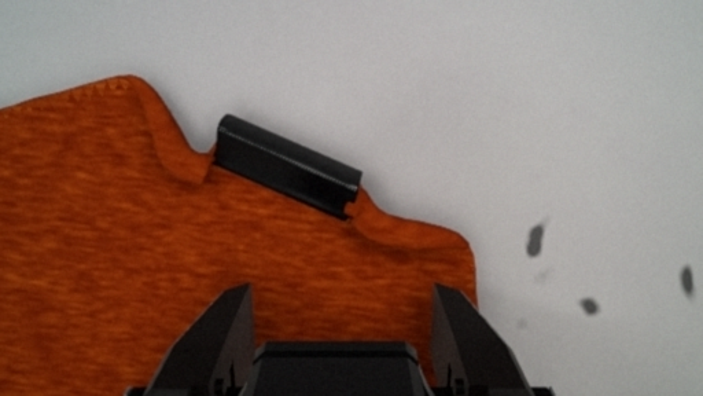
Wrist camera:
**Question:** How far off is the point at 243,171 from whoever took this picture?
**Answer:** about 16.9 cm

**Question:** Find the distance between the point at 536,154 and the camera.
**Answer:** about 17.4 cm

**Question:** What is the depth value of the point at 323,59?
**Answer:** about 17.5 cm

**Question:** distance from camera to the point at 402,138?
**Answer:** about 17.4 cm

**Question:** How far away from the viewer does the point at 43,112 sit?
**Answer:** about 17.1 cm

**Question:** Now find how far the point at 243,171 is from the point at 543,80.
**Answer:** about 10.4 cm

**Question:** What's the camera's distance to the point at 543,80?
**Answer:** about 17.5 cm

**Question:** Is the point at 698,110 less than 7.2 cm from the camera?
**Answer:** no

